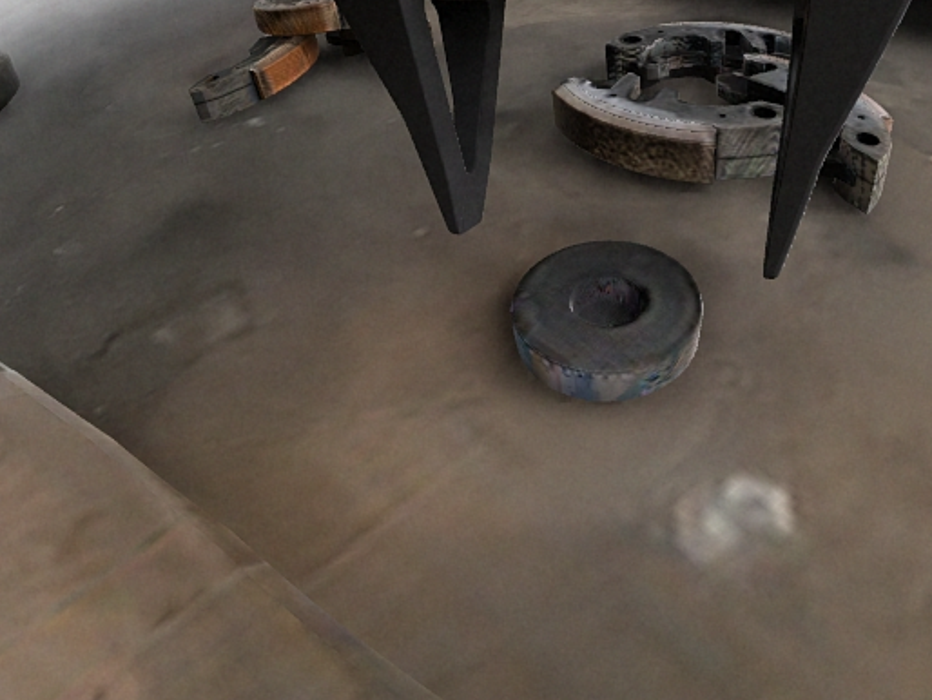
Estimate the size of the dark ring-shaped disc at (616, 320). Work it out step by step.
Physical span ≈ 4.5 cm
Endpoints: (511, 320), (701, 320)
Apparent span = 701 - 511 = 190 px
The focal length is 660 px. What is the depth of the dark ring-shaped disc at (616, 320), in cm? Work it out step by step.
Depth = focal length × physical span / apparent span = 660 × 4.5 / 190 = 15.6 cm
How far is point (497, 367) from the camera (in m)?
0.162
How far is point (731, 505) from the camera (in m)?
0.122
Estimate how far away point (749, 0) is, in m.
0.333
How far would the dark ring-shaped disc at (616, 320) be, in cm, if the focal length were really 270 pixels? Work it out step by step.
Depth = focal length × physical span / apparent span = 270 × 4.5 / 190 = 6.4 cm
